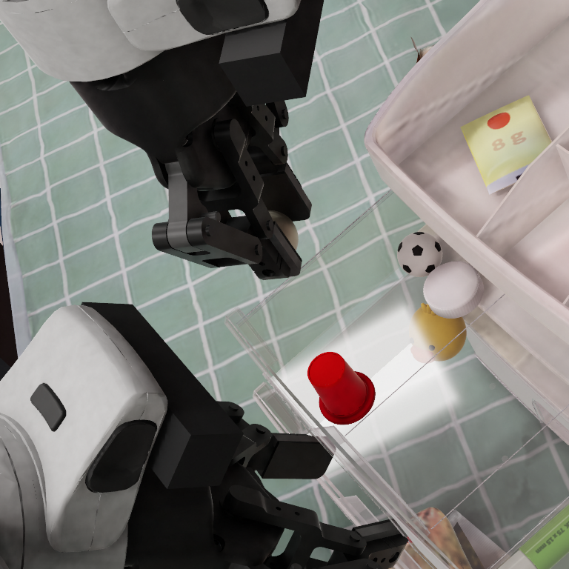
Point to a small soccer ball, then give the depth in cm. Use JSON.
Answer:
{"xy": [419, 250], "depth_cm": 70.4}

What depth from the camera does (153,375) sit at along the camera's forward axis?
1.696 ft

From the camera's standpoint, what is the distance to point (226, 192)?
1.999ft

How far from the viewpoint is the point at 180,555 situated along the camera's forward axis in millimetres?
540

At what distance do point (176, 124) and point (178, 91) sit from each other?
1.7 centimetres

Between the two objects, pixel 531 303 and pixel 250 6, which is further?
pixel 531 303

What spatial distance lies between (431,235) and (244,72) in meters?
0.24

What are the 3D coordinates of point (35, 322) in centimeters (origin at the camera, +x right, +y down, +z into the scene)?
(-18.8, 2.9, 100.8)

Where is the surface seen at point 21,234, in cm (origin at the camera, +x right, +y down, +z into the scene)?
(-20.9, -4.0, 106.6)

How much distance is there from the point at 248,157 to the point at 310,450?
156 millimetres

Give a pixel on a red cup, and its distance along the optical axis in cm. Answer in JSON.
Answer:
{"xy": [350, 395], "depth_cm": 67.6}

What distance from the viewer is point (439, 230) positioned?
651 millimetres

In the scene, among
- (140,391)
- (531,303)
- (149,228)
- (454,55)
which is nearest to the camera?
(140,391)

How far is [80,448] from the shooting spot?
0.49 meters

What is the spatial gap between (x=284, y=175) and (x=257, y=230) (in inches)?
1.71

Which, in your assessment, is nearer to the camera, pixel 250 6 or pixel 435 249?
pixel 250 6

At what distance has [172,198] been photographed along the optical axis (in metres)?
0.57

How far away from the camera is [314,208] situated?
0.96m

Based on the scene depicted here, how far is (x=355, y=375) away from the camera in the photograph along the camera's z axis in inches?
26.71

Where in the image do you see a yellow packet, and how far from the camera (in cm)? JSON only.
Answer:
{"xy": [501, 151], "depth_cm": 66.1}

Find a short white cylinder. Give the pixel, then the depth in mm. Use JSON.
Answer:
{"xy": [456, 282], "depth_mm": 699}
